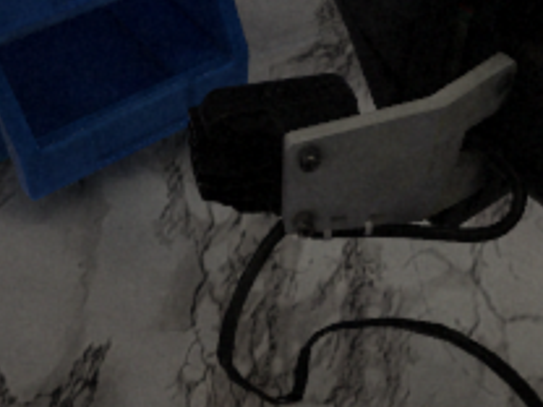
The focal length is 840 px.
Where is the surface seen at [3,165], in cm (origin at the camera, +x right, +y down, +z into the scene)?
(-16.3, -2.1, 53.2)

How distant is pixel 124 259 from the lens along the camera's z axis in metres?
0.493

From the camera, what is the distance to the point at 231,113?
0.237 meters

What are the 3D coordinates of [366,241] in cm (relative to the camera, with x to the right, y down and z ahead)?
(5.9, 2.4, 51.5)

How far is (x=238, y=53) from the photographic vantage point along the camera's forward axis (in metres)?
0.520

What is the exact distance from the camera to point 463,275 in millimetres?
503

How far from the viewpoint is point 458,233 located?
250 mm

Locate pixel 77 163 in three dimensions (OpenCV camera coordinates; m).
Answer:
(-0.109, -0.021, 0.488)

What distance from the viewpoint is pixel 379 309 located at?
48.3 centimetres

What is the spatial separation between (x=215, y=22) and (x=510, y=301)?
0.794 feet

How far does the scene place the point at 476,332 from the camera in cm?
47.8

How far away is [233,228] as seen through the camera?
51.4 cm

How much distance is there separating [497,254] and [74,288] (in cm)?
25.4

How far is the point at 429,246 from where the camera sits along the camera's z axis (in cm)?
51.6
